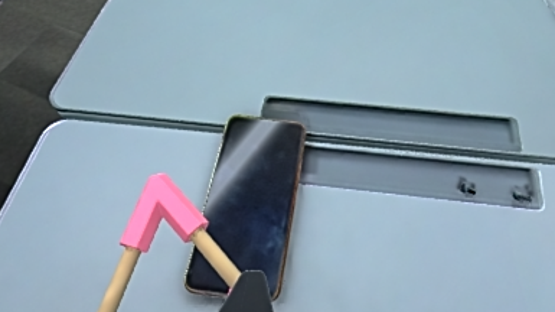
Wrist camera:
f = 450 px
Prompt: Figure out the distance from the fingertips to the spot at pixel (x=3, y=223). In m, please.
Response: 0.389

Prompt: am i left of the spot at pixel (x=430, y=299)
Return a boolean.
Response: True

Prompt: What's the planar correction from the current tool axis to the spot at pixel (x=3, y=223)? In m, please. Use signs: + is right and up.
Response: (-0.247, -0.190)

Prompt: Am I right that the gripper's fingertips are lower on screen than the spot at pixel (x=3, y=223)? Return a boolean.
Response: True

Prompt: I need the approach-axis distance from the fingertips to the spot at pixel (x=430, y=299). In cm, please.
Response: 16.4

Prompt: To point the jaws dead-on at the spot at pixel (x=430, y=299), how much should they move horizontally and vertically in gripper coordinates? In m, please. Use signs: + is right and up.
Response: (0.113, -0.205)

